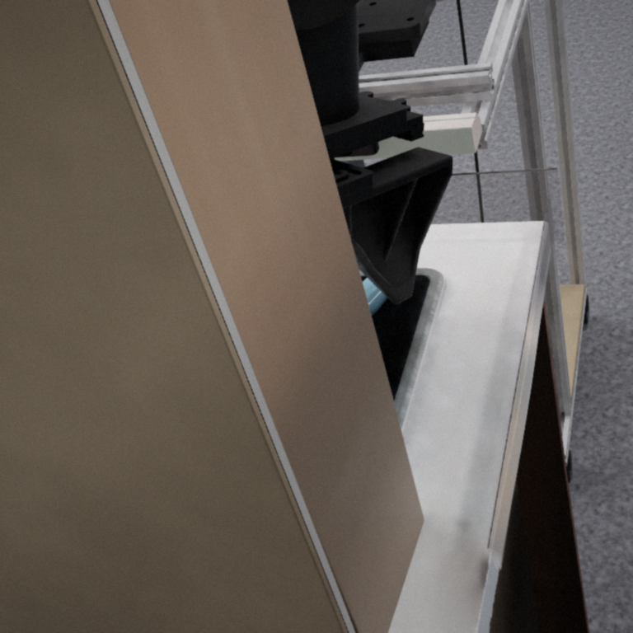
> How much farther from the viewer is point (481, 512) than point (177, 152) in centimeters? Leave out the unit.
17
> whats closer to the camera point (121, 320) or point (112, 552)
point (121, 320)
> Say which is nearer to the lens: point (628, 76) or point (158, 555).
point (158, 555)
